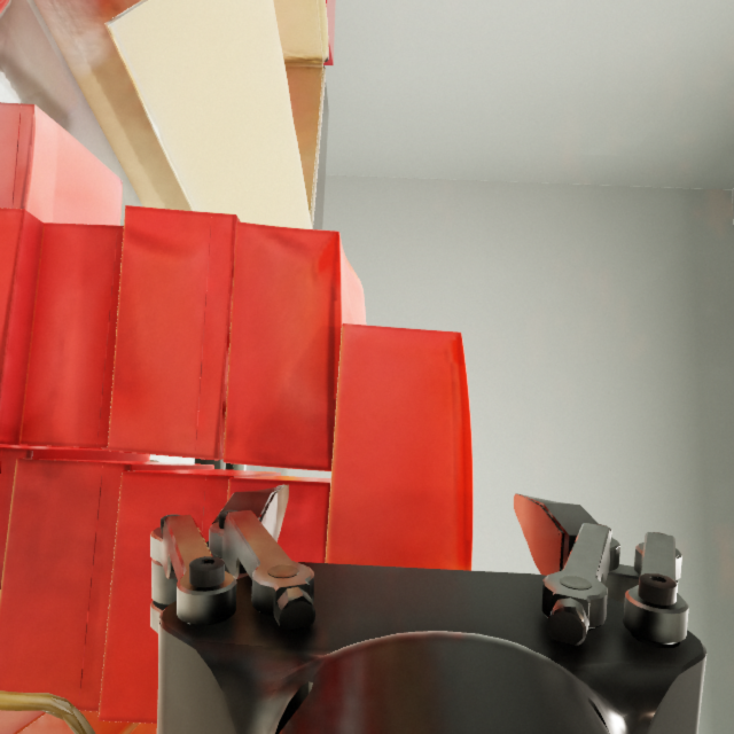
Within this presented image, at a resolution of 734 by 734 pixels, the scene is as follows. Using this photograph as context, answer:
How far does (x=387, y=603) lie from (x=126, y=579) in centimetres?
18.3

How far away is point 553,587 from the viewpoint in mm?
116

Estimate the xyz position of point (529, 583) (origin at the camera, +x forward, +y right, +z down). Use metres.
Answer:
(0.134, 0.032, 0.043)

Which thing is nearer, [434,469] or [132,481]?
[434,469]

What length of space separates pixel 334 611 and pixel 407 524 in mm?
104

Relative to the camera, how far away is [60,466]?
277mm

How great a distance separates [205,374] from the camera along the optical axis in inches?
10.37

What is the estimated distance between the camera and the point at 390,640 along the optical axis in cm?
8.7

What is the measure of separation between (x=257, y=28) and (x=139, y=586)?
1.412 ft

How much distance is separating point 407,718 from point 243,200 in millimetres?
639

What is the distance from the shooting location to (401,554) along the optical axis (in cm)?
21.5

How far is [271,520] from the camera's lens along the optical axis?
0.619 ft

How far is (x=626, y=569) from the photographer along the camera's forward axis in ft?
0.52

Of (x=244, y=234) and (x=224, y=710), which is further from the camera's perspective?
(x=244, y=234)

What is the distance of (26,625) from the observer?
10.52 inches

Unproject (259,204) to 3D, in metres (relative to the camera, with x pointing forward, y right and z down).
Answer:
(0.689, -0.111, -0.167)

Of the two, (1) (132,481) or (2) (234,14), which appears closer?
(1) (132,481)
